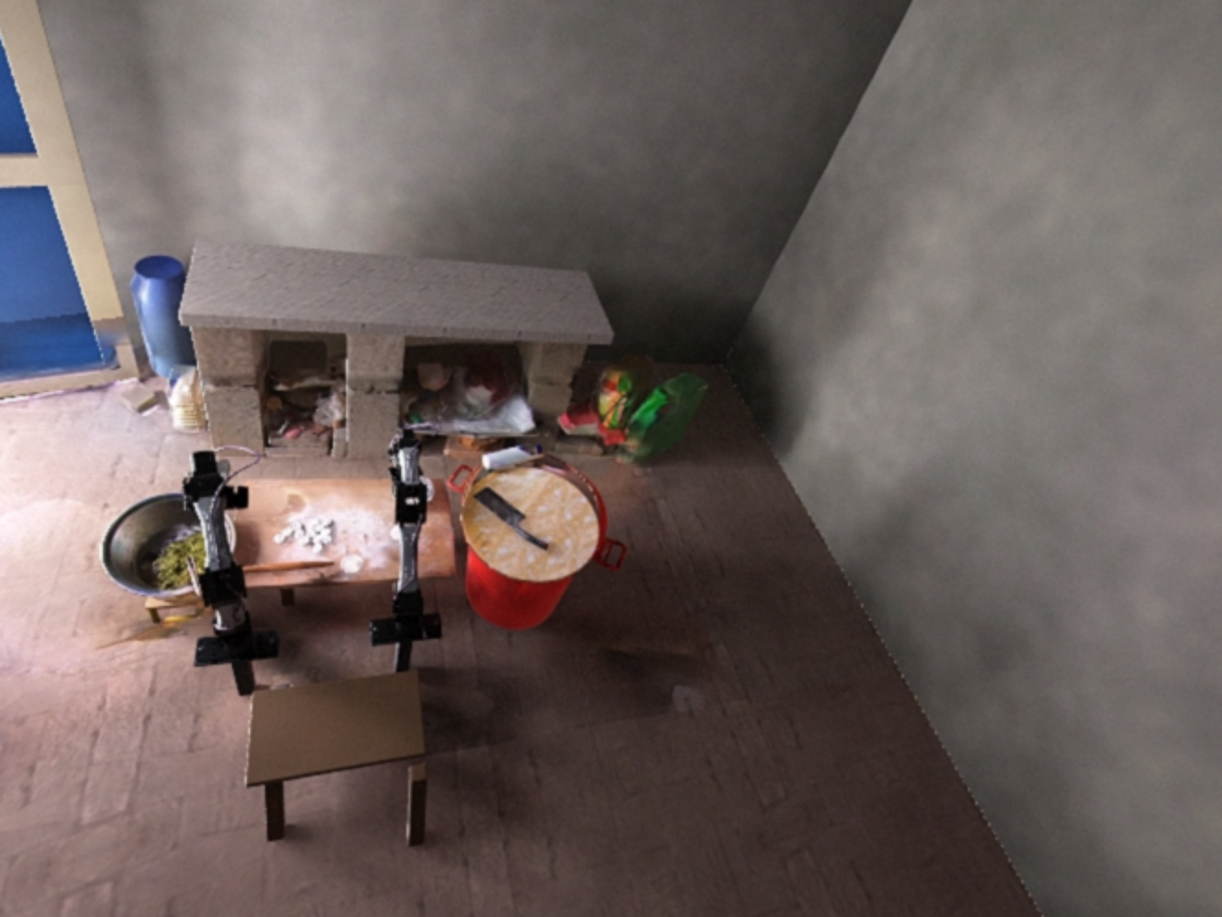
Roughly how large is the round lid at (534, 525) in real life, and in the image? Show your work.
Physical size ≈ 44.3 cm
Opposite edges: (462, 525), (598, 525)
Apparent size = 598 - 462 = 136 px
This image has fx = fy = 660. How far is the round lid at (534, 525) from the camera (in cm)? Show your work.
Depth = focal length · physical size / apparent size = 660 · 44.3 / 136 = 215.0 cm
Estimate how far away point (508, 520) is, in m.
2.098
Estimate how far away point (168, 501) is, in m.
2.036
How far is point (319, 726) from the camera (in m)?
1.811
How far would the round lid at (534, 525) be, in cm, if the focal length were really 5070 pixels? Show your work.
Depth = focal length · physical size / apparent size = 5070 · 44.3 / 136 = 1651.5 cm
